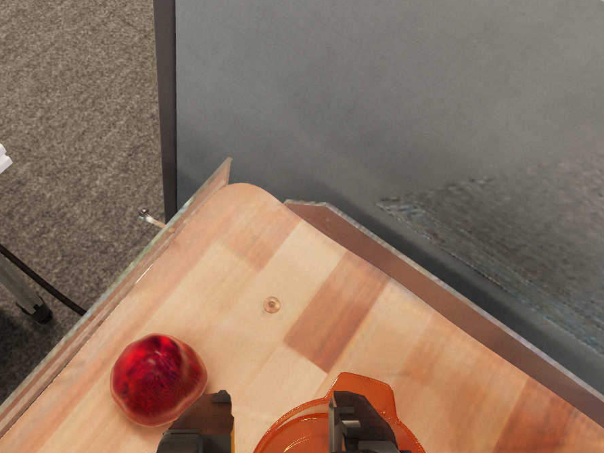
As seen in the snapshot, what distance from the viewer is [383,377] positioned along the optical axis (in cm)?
29.5

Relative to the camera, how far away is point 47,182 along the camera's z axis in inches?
33.71

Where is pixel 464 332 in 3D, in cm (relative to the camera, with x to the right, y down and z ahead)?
(8.8, 5.8, 31.3)

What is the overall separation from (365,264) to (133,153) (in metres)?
0.668

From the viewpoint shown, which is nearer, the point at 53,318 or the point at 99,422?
the point at 99,422

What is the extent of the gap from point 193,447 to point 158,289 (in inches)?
5.85

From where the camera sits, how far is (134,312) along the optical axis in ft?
0.938

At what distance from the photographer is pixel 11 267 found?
1.926 feet

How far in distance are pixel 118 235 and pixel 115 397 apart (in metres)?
0.623

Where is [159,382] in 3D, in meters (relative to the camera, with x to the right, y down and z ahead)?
(-0.058, 0.063, 0.232)

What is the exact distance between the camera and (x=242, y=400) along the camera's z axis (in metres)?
0.278

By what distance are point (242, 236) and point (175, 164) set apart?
0.254m

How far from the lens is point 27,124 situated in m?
0.888

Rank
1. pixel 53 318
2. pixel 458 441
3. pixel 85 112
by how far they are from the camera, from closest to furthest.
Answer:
pixel 458 441 → pixel 53 318 → pixel 85 112

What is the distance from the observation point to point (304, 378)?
28.8 centimetres

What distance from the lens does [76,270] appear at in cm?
81.2

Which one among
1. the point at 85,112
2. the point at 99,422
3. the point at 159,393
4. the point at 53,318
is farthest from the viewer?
the point at 85,112

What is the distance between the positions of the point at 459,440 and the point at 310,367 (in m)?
0.083

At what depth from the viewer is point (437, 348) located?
30.7cm

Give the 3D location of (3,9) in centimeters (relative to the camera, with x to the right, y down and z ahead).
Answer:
(-50.5, -36.6, 96.3)

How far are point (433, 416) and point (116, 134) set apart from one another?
755mm

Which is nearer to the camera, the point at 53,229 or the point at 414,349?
the point at 414,349

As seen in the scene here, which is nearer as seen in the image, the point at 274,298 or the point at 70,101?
the point at 274,298
